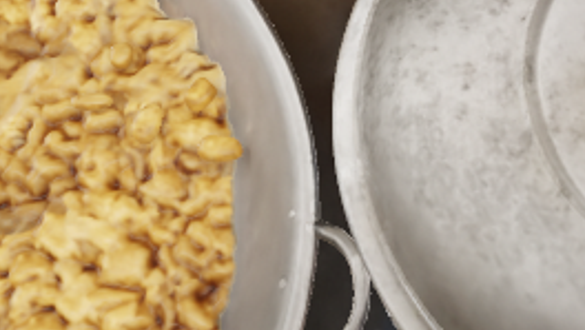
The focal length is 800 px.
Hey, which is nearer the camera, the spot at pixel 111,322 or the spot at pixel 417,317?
spot at pixel 417,317
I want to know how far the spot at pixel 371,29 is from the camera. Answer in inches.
18.8
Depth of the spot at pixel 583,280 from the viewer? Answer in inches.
15.5
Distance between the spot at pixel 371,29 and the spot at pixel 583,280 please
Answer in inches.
7.2
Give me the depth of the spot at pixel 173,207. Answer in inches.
25.7
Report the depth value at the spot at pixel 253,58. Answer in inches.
25.2
